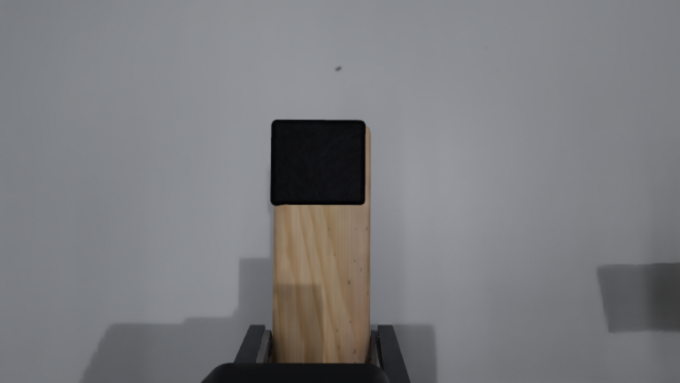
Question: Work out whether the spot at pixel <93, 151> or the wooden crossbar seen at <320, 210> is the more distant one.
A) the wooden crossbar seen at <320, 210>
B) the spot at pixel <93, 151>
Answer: B)

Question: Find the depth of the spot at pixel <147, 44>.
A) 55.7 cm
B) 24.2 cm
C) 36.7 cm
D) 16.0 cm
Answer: B)

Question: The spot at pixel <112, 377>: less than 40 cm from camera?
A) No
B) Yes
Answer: B)

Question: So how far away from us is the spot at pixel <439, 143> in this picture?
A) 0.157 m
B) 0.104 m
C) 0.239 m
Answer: C)

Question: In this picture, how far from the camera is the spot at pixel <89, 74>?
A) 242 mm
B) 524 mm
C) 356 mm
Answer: A)

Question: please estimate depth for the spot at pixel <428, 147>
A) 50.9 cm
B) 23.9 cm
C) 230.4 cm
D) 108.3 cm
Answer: B)

